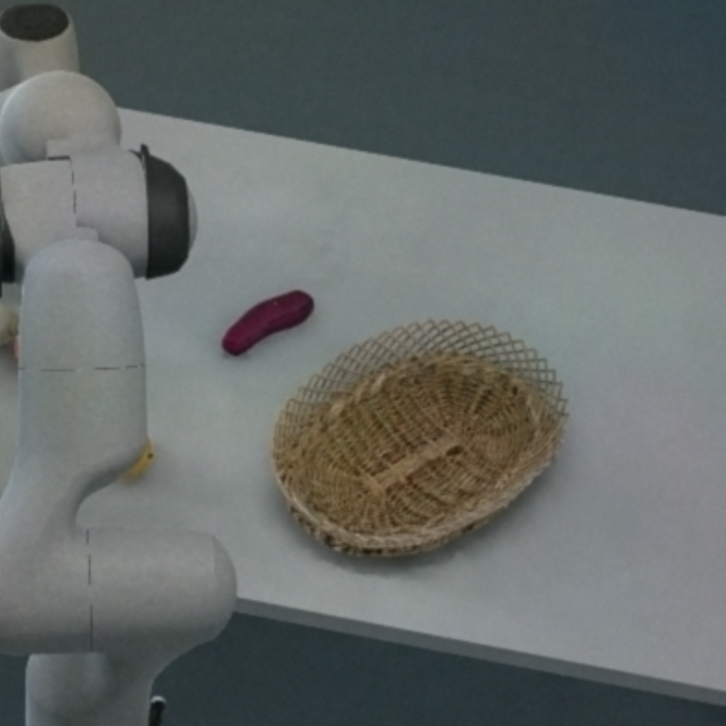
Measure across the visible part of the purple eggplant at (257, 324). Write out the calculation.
Physical size ≈ 10.8 cm
Edge pixels: (221, 343), (312, 296)
Size in the image = √((312 − 221)² + (343 − 296)²) = 102 px
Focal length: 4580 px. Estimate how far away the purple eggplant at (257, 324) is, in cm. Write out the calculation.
Depth = focal length × physical size / size in the image = 4580 × 10.8 / 102 = 484.9 cm
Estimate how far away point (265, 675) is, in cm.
527.3
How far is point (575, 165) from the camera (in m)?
5.758
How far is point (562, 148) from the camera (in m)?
5.775
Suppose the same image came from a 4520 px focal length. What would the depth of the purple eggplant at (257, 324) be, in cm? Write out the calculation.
Depth = focal length × physical size / size in the image = 4520 × 10.8 / 102 = 478.6 cm
